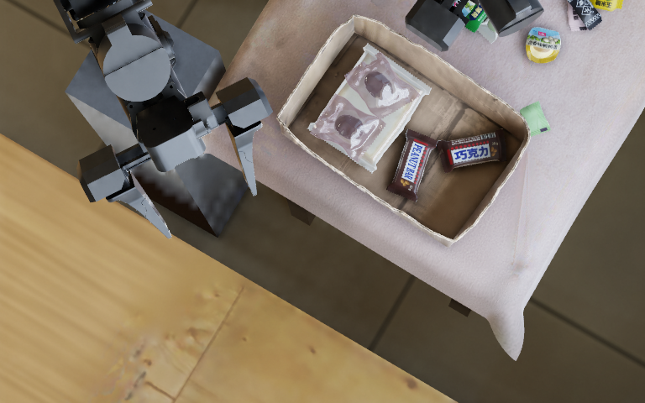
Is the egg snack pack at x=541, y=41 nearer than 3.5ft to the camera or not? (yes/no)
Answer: No
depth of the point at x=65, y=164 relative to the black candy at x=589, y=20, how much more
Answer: Looks like 2.4ft.
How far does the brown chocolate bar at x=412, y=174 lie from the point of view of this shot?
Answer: Looks like 6.0ft.
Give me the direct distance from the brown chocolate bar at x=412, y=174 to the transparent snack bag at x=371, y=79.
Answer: Around 0.4ft.
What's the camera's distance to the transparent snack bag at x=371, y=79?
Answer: Maybe 6.0ft.
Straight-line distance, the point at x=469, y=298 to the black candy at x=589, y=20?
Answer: My estimate is 1.2ft.
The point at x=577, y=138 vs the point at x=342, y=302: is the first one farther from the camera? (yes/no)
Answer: No
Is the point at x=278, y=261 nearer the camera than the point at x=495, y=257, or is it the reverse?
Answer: The point at x=495, y=257, I think.
